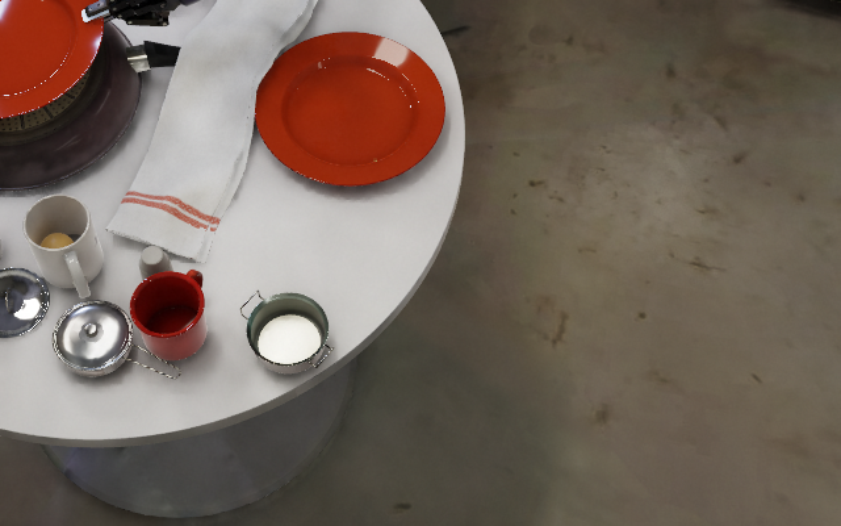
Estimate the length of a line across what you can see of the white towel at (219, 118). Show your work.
True size ~ 13.3 cm
Edges: (165, 95), (252, 132)
Size in pixels = sqrt((252 - 165)**2 + (132 - 95)**2) = 95 px
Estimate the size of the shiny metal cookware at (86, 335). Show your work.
True size ~ 9.5 cm
Edges: (54, 335), (132, 335)
Size in pixels = 132 - 54 = 78 px
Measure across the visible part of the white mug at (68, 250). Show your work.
True size ~ 13.3 cm
Edges: (45, 197), (88, 295)
Size in pixels = sqrt((88 - 45)**2 + (295 - 197)**2) = 107 px
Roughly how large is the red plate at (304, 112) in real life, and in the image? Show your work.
True size ~ 25.7 cm
Edges: (254, 109), (445, 109)
Size in pixels = 445 - 254 = 191 px
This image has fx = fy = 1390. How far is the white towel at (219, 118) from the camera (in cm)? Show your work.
Distance from the camera = focal length * true size / size in pixels = 1390 * 13.3 / 95 = 194.6 cm
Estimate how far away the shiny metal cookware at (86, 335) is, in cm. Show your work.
Distance from the camera = focal length * true size / size in pixels = 1390 * 9.5 / 78 = 169.3 cm
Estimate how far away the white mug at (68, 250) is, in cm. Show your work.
Distance from the camera = focal length * true size / size in pixels = 1390 * 13.3 / 107 = 172.8 cm
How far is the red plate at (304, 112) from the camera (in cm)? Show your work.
Distance from the camera = focal length * true size / size in pixels = 1390 * 25.7 / 191 = 187.0 cm
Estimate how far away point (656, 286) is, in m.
2.631
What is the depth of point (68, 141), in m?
1.806
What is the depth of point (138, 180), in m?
1.831
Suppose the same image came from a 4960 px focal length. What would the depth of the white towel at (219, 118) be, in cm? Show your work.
Distance from the camera = focal length * true size / size in pixels = 4960 * 13.3 / 95 = 694.4 cm
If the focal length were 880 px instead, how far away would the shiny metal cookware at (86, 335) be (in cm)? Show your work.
Distance from the camera = focal length * true size / size in pixels = 880 * 9.5 / 78 = 107.2 cm
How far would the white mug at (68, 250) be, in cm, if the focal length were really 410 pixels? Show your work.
Distance from the camera = focal length * true size / size in pixels = 410 * 13.3 / 107 = 51.0 cm
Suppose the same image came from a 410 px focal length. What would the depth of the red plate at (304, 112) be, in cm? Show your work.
Distance from the camera = focal length * true size / size in pixels = 410 * 25.7 / 191 = 55.2 cm
